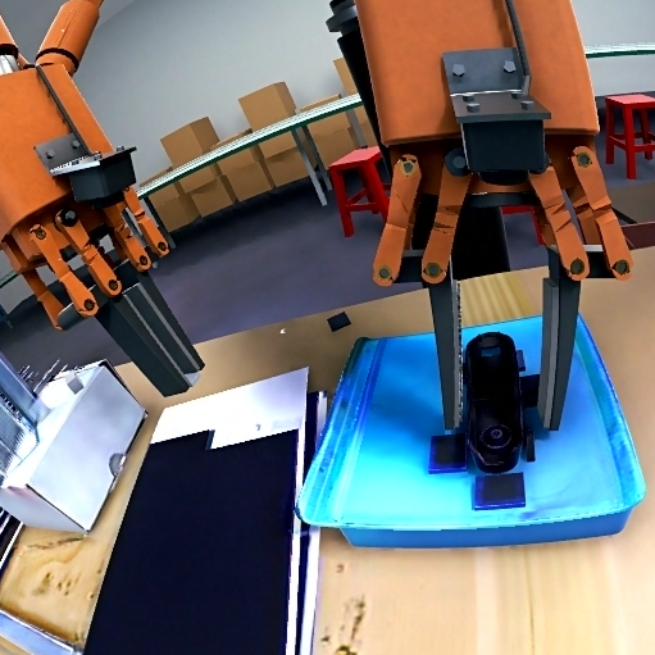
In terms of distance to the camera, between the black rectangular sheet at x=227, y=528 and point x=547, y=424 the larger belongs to the black rectangular sheet at x=227, y=528.
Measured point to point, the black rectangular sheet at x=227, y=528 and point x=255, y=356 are 17.0 centimeters apart.
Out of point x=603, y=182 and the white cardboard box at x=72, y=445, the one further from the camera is the white cardboard box at x=72, y=445.
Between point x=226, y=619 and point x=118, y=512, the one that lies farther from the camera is point x=118, y=512.
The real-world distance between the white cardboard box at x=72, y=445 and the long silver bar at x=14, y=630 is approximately 14.8 centimeters.
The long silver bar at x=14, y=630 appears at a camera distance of 16.5 centimeters.
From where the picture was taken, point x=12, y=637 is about 16.0 centimeters away.
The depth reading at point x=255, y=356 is 35.4 centimeters.
